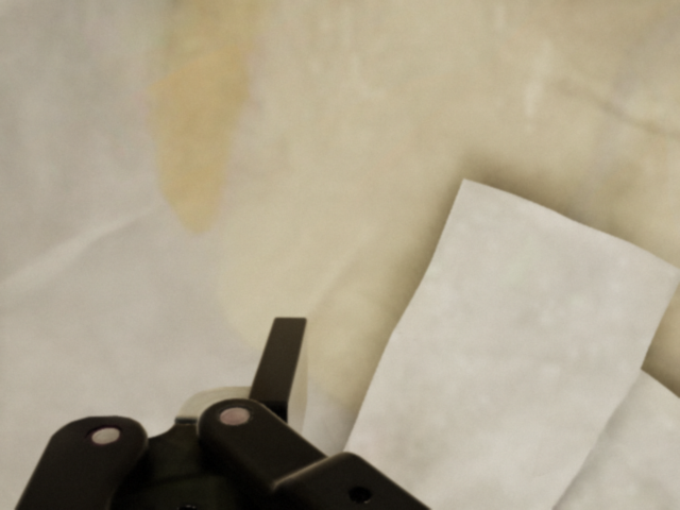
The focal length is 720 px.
**Question:** Give the horizontal offset in the image from the fingertips to point column 655, row 376.
(a) right by 0.059 meters (b) left by 0.059 meters
**Answer:** (a)

**Question:** Approach-axis distance from fingertips to point column 655, row 376, please.
(a) 0.007 meters (b) 0.024 meters (c) 0.045 meters (d) 0.013 meters
**Answer:** (c)

**Question:** Say the move that gets the fingers lined up with point column 301, row 49.
(a) right by 0.046 meters, up by 0.062 meters (b) left by 0.046 meters, up by 0.062 meters (c) right by 0.046 meters, down by 0.062 meters (d) left by 0.046 meters, down by 0.062 meters
**Answer:** (b)

**Question:** What move in the plane normal to the approach direction makes the tool tip face point column 117, row 116 head-on?
(a) right by 0.091 meters, down by 0.047 meters (b) left by 0.091 meters, up by 0.047 meters (c) left by 0.091 meters, down by 0.047 meters (d) right by 0.091 meters, up by 0.047 meters
**Answer:** (b)

